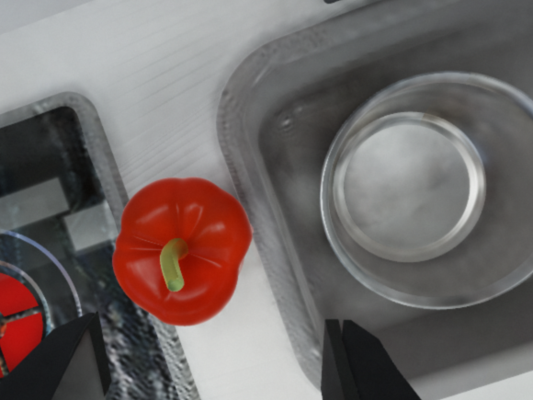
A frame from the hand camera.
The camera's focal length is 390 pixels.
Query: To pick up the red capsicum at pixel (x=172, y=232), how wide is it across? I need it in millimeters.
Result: 43 millimeters
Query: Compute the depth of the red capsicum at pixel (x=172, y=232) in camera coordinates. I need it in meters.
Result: 0.131 meters
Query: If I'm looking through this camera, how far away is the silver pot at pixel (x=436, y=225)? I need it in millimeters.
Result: 235 millimeters
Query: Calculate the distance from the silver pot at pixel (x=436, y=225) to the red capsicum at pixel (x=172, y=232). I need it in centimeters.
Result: 17.3 centimeters
